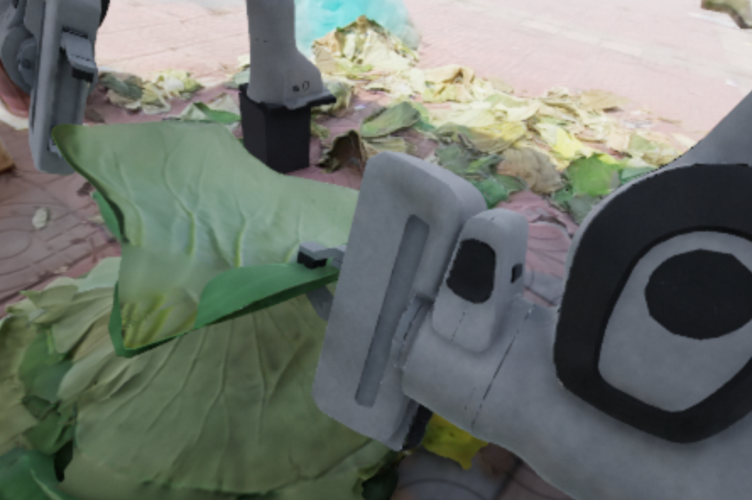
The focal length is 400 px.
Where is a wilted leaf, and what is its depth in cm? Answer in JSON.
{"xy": [485, 137], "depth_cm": 142.1}
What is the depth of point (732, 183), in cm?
14.2
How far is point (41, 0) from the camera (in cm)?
39.9
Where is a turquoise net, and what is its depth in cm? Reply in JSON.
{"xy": [303, 39], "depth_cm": 190.5}
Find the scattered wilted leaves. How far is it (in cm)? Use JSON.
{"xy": [561, 115], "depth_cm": 166.1}
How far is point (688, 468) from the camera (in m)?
0.16
